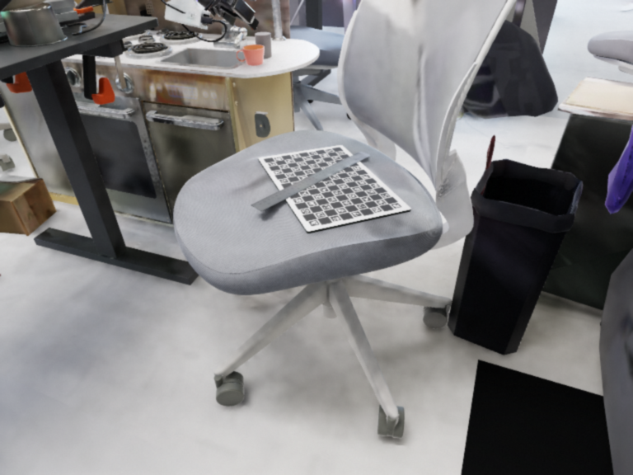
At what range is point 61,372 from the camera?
106.6 cm

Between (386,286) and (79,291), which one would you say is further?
(79,291)

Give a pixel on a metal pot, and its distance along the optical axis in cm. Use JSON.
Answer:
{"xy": [32, 32], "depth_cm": 76.7}

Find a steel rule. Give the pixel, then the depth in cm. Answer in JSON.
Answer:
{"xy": [266, 201], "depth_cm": 79.4}

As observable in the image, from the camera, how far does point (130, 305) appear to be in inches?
48.97

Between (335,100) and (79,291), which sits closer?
(79,291)

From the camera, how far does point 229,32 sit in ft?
4.26

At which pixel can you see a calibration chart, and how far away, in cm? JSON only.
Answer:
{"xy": [342, 194], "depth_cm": 82.3}

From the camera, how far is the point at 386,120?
3.065ft

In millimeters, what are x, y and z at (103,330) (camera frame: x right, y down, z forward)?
(-570, 248, 1171)

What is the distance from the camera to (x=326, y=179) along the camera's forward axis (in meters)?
0.87

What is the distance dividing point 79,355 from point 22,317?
0.835ft

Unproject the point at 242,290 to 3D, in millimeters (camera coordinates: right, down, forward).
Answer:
(-121, 87, 720)

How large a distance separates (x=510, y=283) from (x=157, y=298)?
94.1 centimetres

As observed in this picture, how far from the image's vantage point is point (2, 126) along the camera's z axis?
2106mm

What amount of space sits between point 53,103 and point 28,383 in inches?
26.64

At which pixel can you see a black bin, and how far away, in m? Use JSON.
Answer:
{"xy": [522, 209], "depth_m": 0.861}

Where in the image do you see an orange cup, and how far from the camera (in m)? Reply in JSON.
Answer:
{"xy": [253, 52], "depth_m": 1.138}

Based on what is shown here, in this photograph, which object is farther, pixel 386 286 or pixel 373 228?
pixel 386 286

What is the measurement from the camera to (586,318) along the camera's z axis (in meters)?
1.17

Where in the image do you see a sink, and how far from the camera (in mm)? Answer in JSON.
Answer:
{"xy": [220, 60], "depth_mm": 1319}

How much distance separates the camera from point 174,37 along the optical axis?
4.508 ft

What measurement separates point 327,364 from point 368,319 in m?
0.18
